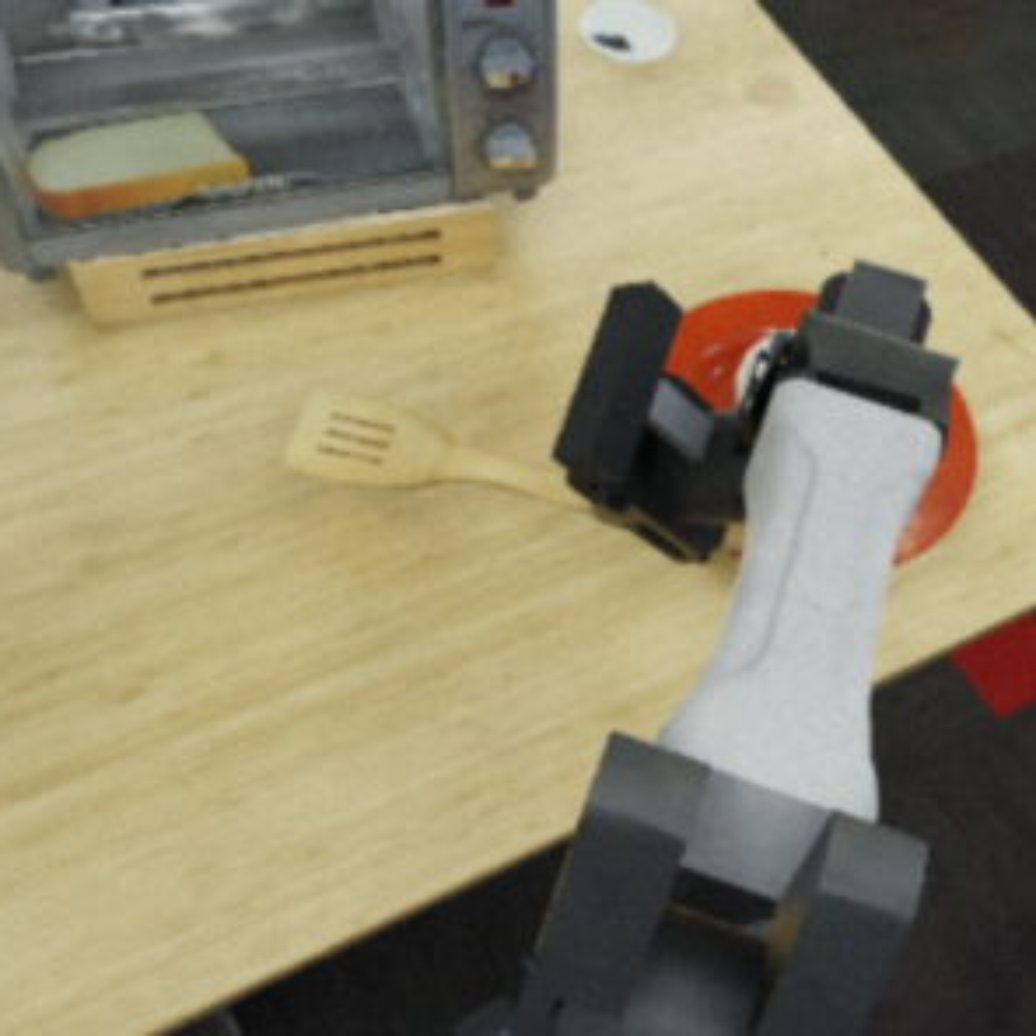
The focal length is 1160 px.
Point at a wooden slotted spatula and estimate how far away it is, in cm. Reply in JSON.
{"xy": [411, 467], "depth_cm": 72.2}
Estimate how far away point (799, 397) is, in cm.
42.9
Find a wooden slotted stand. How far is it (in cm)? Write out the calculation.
Location: (302, 260)
Endpoints: (80, 293), (496, 229)
Size in the image = √((496 - 80)² + (293 - 229)²) = 421 px
Physical size ≈ 29.7 cm
Distance = focal length · physical size / size in the image = 1160 · 29.7 / 421 = 81.8 cm
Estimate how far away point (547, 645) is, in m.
0.752
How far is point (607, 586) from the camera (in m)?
0.780
